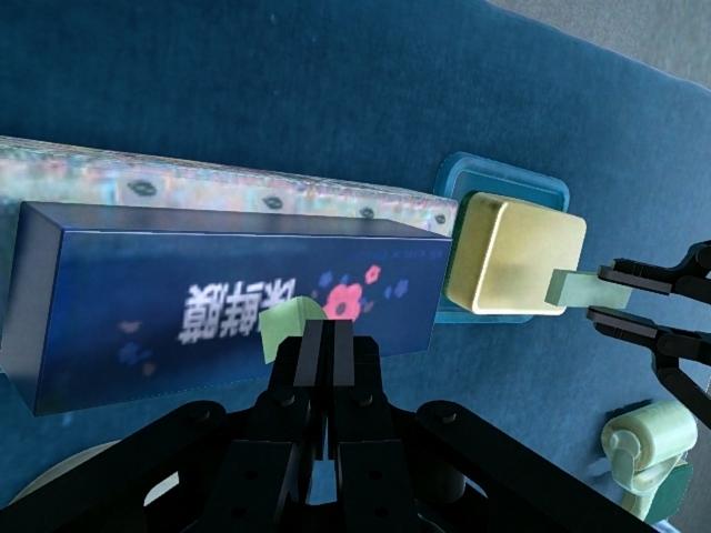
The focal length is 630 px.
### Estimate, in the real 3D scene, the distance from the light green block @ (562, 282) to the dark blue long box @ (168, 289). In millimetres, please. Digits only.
232

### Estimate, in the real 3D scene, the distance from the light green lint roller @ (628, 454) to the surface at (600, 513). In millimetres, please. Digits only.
550

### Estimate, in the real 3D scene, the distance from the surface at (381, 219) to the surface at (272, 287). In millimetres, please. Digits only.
96

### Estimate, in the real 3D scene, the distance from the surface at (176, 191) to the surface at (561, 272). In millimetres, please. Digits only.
217

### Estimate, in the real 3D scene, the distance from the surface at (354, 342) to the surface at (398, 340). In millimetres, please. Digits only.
94

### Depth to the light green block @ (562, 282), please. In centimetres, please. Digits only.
34.6

